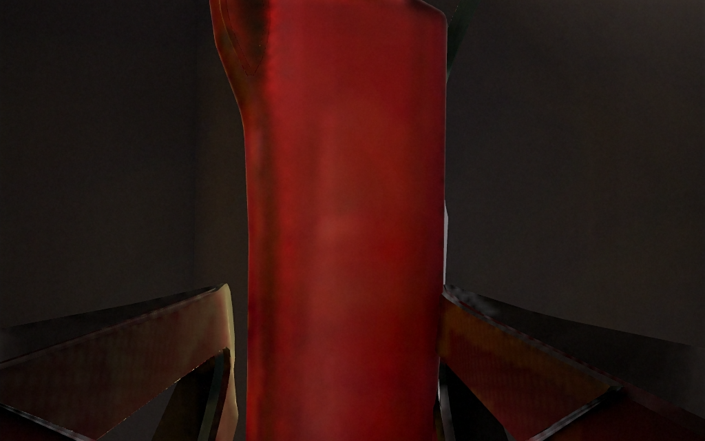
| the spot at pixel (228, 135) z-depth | 14.7 cm |
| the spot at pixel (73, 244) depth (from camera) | 11.4 cm |
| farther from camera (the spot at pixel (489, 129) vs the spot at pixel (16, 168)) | the spot at pixel (489, 129) |
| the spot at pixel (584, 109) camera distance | 11.9 cm |
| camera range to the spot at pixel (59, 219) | 11.1 cm |
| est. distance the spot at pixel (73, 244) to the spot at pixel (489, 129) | 9.6 cm |
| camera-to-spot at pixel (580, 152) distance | 11.8 cm |
